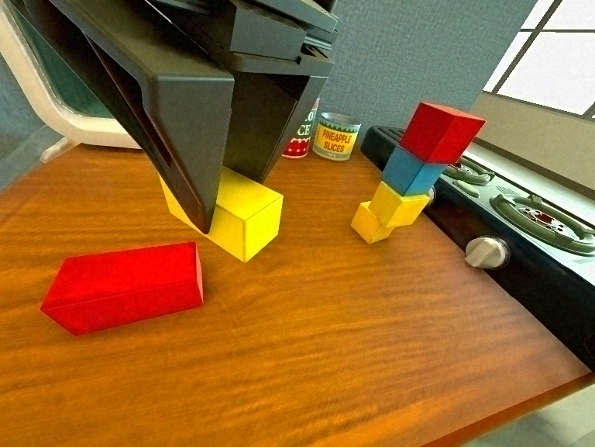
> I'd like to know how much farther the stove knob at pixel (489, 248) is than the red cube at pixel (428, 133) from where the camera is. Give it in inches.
2.0 in.
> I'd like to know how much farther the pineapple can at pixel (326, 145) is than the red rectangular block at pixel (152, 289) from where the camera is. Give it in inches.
8.4 in.
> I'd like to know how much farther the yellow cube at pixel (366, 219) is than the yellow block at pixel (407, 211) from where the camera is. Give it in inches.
1.1 in.
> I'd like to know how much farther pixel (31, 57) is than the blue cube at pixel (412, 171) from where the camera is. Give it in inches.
1.2 in.
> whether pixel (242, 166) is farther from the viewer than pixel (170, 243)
No.
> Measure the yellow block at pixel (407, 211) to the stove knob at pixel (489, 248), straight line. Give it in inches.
3.5 in.
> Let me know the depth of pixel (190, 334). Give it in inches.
4.6 in.
